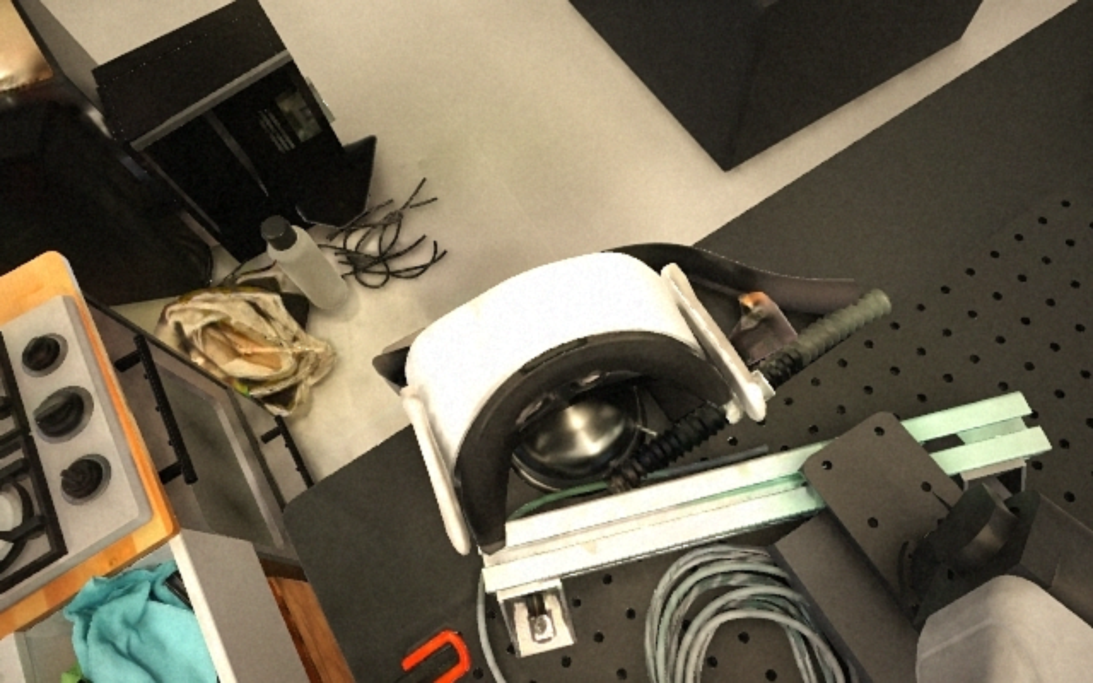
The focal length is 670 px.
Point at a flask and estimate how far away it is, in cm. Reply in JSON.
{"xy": [320, 282], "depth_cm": 128.3}
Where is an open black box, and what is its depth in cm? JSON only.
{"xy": [251, 111], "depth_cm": 133.0}
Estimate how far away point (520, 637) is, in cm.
42.9
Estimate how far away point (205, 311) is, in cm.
122.5
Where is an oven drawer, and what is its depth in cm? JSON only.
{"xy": [286, 467], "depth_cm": 113.4}
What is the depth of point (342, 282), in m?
1.358
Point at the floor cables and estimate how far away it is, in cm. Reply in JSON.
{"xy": [332, 236], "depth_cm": 142.4}
